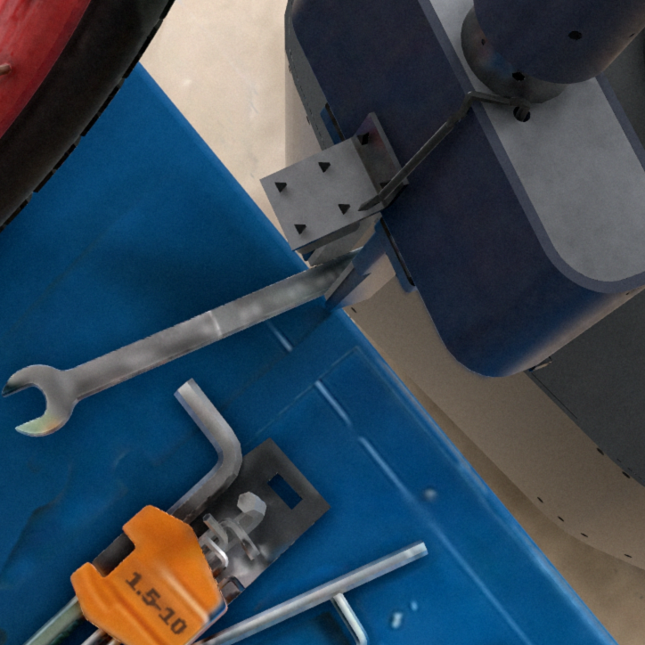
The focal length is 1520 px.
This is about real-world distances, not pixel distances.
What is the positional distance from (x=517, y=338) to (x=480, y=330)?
0.014m

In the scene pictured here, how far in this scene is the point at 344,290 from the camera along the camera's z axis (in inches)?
23.26

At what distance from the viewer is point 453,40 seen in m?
0.451

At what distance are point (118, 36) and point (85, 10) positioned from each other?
19 millimetres

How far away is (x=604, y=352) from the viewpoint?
101.6 cm

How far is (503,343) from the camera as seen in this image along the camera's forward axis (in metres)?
0.481

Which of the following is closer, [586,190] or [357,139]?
[586,190]

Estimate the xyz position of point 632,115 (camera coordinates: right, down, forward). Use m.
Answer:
(0.215, -0.144, 1.057)

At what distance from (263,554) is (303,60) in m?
0.520

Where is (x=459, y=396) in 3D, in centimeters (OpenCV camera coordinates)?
(10.8, 5.9, 120.7)

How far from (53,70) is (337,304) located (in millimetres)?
141

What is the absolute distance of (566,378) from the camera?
101.1cm

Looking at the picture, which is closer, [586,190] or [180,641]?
[586,190]

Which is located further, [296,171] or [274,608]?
[274,608]

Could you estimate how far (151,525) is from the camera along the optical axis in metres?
0.608

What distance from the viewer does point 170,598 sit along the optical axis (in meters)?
0.602

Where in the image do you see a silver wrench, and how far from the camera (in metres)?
(111, 364), 0.604 metres

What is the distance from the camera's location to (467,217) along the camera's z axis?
466mm
